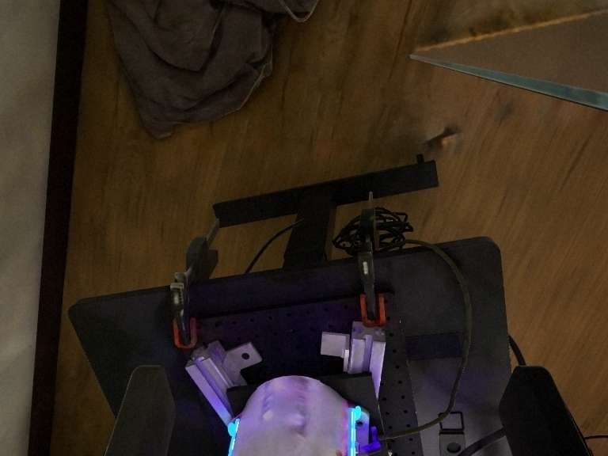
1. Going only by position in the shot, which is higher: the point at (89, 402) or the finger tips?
In the shot, the finger tips appear higher than the point at (89, 402).
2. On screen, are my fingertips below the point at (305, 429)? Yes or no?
No.
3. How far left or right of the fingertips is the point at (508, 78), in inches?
Approximately 6.9 in right.
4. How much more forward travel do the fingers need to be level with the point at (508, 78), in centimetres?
Around 34.0 cm to go.
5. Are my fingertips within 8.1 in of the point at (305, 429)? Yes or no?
no
